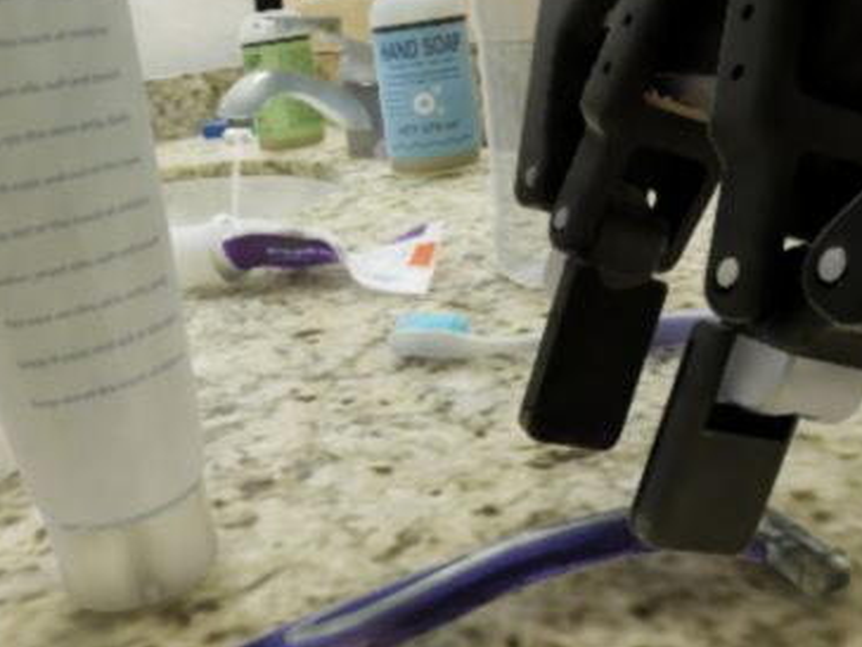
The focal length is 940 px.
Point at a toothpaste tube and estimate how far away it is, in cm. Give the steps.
Pixel: (249, 235)
Opposite edges: (211, 252), (437, 254)
Span in the image = sqrt((437 - 211)^2 + (254 - 252)^2) = 226 px
Physical span: about 10.5 cm
Distance = focal length * physical span / span in the image = 940 * 10.5 / 226 = 43.7 cm
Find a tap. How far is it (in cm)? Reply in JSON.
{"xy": [351, 110], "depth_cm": 77.8}
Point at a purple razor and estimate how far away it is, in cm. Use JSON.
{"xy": [394, 626], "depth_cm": 16.4}
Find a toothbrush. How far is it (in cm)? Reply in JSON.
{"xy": [420, 340], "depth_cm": 31.3}
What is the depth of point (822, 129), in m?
0.136
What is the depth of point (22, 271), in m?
0.175
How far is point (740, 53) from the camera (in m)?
0.138
